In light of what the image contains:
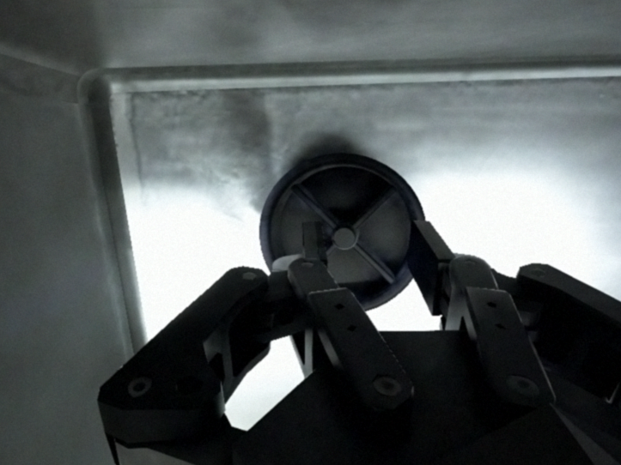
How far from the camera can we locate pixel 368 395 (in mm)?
74

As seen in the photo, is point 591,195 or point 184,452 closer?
point 184,452

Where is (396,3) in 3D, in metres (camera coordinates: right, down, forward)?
(0.023, -0.061, 0.110)

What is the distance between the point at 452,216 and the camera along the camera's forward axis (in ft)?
0.753

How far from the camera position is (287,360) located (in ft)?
0.803

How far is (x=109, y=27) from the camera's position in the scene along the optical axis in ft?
0.397

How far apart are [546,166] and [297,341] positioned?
0.585 feet

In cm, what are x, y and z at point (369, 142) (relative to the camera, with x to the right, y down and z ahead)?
(3.1, -4.7, 21.4)

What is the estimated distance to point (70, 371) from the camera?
17.3cm

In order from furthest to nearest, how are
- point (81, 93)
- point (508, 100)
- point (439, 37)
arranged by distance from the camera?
point (508, 100), point (81, 93), point (439, 37)

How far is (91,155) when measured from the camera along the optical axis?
0.197 metres

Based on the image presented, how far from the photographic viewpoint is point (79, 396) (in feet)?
0.588

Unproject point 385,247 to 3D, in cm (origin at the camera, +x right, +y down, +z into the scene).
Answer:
(3.9, 0.8, 21.8)

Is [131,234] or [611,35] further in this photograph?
[131,234]

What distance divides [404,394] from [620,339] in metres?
0.066

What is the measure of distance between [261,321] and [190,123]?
121 mm

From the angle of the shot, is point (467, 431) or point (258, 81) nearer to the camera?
point (467, 431)

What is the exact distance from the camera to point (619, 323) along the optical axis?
0.336ft

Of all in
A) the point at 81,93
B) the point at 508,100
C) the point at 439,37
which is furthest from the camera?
the point at 508,100

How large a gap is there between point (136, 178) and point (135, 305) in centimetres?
7.0

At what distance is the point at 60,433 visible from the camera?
165mm

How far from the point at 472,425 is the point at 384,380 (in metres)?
0.018

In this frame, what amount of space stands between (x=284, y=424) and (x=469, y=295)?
0.057 metres
